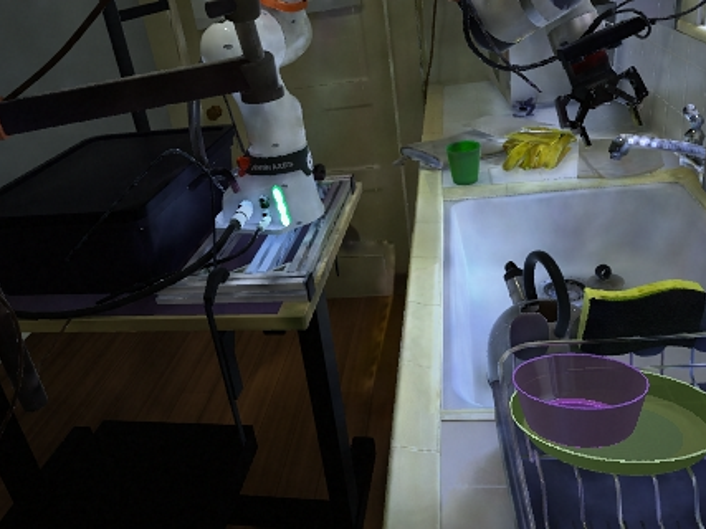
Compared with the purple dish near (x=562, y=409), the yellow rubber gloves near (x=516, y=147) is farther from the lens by 0.9 metres.
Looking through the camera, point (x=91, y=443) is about 1.9 metres away.
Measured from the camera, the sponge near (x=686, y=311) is 0.6 metres away.
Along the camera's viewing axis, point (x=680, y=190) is 1.3 metres out.
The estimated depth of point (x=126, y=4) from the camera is 2.4 metres.
